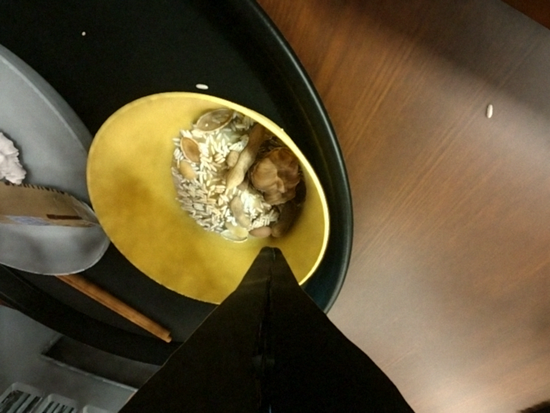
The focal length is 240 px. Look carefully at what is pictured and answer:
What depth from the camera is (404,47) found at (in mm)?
115

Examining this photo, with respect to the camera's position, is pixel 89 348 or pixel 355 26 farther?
pixel 89 348

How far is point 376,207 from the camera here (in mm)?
159

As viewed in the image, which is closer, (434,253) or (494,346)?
(434,253)

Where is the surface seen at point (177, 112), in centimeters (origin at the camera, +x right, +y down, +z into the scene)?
(-4.9, -4.7, 12.2)

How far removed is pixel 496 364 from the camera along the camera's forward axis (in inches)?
8.64

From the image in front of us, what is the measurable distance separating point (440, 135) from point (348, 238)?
0.075 meters

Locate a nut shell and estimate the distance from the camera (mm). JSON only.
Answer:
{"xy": [193, 153], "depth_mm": 144}

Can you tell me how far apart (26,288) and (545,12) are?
1.410 ft

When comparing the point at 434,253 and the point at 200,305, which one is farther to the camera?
the point at 200,305

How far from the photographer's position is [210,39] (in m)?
0.121

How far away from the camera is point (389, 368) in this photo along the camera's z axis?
248mm

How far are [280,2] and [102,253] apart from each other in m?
0.197

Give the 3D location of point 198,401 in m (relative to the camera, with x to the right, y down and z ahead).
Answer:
(-0.010, 0.026, 0.032)

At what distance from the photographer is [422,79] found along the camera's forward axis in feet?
0.394

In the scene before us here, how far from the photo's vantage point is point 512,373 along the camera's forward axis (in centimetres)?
22.2

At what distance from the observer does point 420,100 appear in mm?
125

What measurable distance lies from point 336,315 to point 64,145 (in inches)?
9.71
